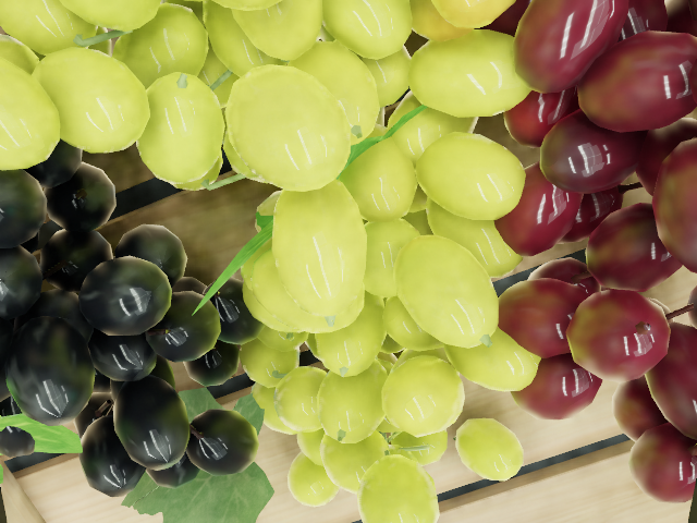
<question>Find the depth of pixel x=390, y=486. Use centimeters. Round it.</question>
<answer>From where the picture was taken, pixel x=390, y=486 is about 17 centimetres away.</answer>
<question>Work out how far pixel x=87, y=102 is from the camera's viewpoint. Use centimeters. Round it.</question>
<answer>Pixel x=87, y=102 appears at a camera distance of 14 centimetres.</answer>
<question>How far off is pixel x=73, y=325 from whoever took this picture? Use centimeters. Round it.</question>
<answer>Looking through the camera, pixel x=73, y=325 is about 18 centimetres away.</answer>
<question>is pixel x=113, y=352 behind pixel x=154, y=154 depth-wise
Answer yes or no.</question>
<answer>yes</answer>
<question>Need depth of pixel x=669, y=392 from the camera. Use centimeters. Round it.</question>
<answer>From the lens, pixel x=669, y=392 is about 17 centimetres away.</answer>
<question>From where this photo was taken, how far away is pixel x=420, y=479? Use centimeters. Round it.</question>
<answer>The range from the camera to pixel x=420, y=479 is 17 centimetres.</answer>
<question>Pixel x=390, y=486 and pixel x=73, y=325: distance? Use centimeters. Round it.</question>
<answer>The actual distance between pixel x=390, y=486 and pixel x=73, y=325 is close to 8 centimetres.</answer>
